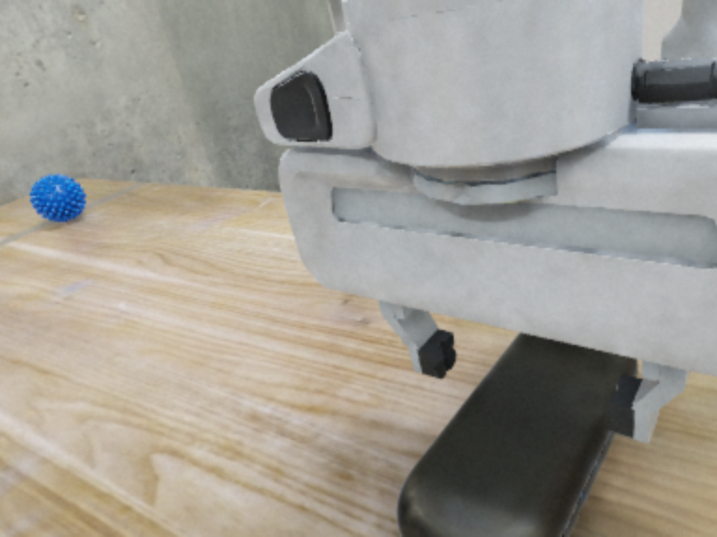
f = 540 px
**Question:** What's the distance from my viewpoint to the blue spiky ball at [45, 198]? Use a full sentence.
**Answer:** The depth at the blue spiky ball at [45, 198] is 0.74 meters.

**Question:** Tell me the distance from the viewpoint to the surface at [282, 260]. Use a full sentence.
**Answer:** The camera's distance to the surface at [282, 260] comes out to 0.52 meters.

**Question:** Does the surface at [338, 256] lie farther from the camera than the surface at [561, 284]? True or false?
**Answer:** true

**Question:** Identify whichever of the surface at [484, 422] and the surface at [120, 36] lies farther from the camera. Use a full sentence.
**Answer:** Seen from the camera, of the surface at [484, 422] and the surface at [120, 36] the further one is the surface at [120, 36].

**Question:** From the camera's point of view, is the surface at [322, 379] more than 0.15 meters away? True or false?
**Answer:** true

